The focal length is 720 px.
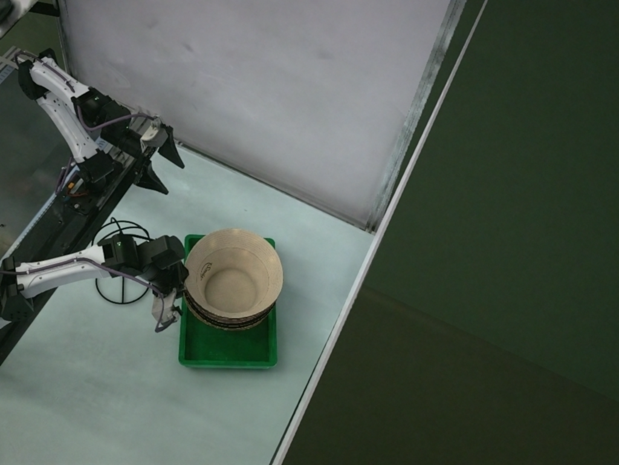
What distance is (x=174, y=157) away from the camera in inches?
71.26

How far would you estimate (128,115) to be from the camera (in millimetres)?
1622

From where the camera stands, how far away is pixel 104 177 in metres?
2.044

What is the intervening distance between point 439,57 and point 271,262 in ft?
2.145

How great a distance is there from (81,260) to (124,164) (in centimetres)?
72.2

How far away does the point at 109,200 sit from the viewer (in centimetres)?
208.5

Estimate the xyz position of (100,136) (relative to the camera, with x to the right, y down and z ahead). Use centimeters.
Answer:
(-50.2, -23.0, 172.3)

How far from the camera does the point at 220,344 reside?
190.0 centimetres

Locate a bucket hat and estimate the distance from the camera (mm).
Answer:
[225, 260], 1883 mm

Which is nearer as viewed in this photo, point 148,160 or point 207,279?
point 148,160

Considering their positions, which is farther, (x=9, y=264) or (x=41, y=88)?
(x=41, y=88)

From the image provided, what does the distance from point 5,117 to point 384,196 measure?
3.805 feet

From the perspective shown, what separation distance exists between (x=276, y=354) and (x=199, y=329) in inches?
8.86

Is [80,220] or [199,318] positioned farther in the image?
[80,220]

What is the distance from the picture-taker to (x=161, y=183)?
175.2 cm

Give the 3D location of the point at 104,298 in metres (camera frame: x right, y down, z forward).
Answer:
(-0.544, 0.174, 1.908)

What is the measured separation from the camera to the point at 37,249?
1.950 meters

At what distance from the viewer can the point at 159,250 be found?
5.027 feet
